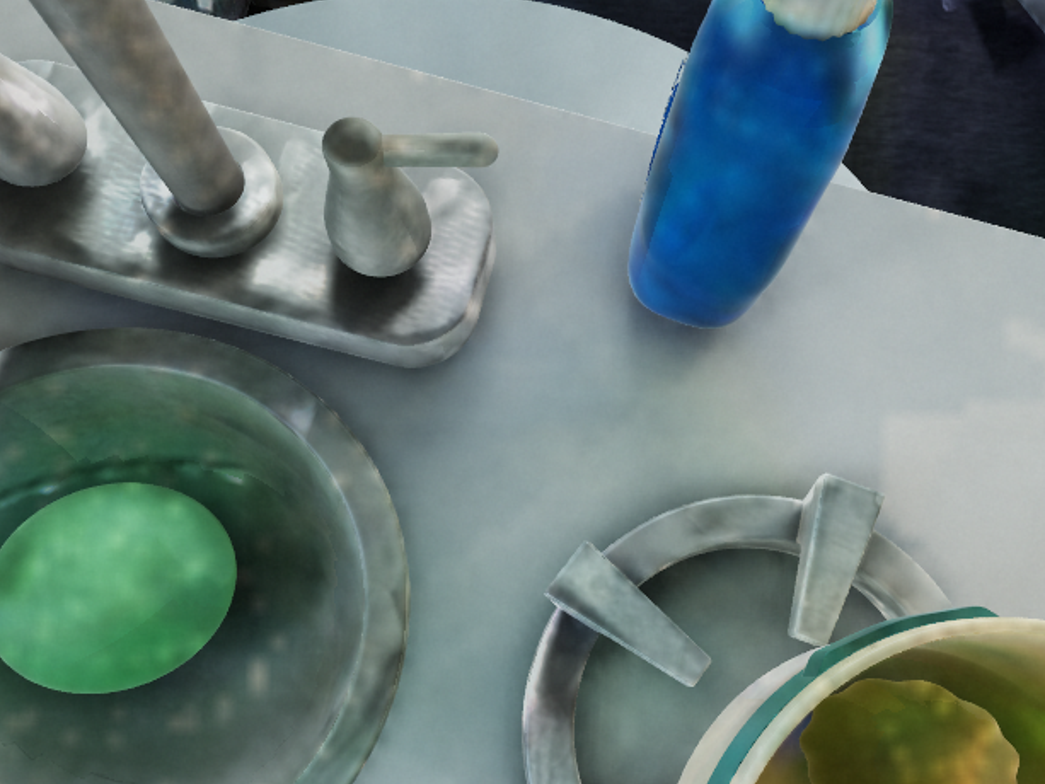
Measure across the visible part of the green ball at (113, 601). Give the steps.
Real size ≈ 6.1 cm
Endpoints: (76, 491), (141, 685)
Size in pixels = √((141 - 76)² + (685 - 491)²) = 205 px
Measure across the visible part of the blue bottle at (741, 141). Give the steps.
Real size ≈ 4.3 cm
Endpoints: (663, 112), (833, 176)
Size in pixels = √((833 - 663)² + (176 - 112)²) = 182 px
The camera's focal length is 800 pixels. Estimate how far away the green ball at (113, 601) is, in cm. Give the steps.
Distance = focal length · real size / size in pixels = 800 · 6.1 / 205 = 23.8 cm
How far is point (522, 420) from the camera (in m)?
0.24
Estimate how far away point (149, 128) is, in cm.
18.6
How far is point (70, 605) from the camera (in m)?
0.22
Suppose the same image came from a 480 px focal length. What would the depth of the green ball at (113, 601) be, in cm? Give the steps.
Distance = focal length · real size / size in pixels = 480 · 6.1 / 205 = 14.3 cm
